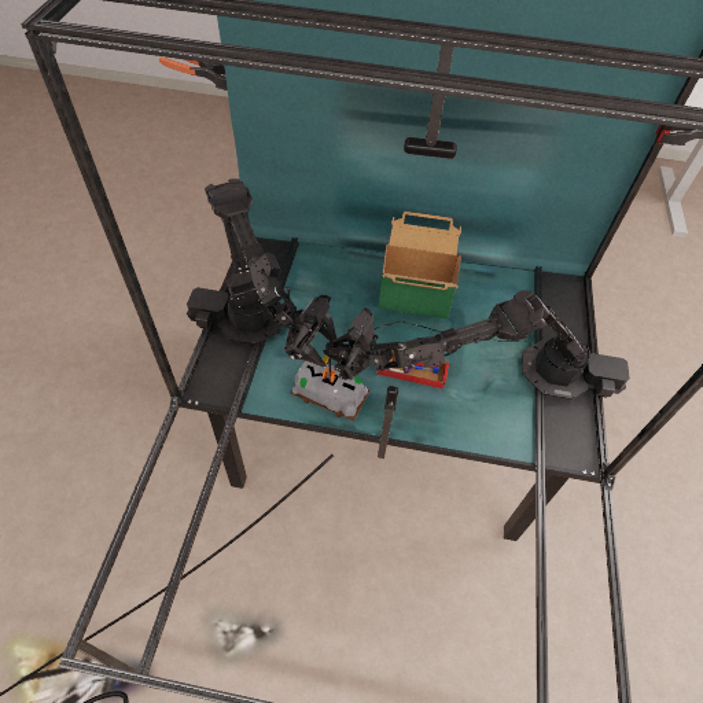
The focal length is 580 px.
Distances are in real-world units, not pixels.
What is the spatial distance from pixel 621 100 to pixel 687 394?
0.692m

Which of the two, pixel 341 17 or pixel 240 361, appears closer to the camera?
pixel 341 17

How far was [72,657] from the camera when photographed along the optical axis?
4.034 feet

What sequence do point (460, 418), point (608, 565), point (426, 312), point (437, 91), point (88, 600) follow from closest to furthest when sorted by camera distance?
point (437, 91), point (88, 600), point (608, 565), point (460, 418), point (426, 312)

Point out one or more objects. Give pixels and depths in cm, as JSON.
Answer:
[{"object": "tray", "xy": [427, 381], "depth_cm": 167.3}, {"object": "gable box", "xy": [430, 253], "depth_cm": 179.9}]

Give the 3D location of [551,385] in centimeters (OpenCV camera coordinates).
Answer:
(57.9, 9.7, 167.5)

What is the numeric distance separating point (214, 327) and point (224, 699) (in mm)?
1004

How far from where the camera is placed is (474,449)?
5.171ft

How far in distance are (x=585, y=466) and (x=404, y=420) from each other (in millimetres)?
501

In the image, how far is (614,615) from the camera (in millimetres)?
1321

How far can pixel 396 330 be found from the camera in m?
1.811

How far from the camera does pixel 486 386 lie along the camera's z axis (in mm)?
1700

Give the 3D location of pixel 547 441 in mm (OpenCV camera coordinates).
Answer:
(542, 249, 1601)

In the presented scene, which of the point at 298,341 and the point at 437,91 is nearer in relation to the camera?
the point at 437,91

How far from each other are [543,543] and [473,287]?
2.813 ft

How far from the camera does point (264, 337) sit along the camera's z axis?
1741 mm

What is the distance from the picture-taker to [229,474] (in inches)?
84.70

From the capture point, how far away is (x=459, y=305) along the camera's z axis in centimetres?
188.2
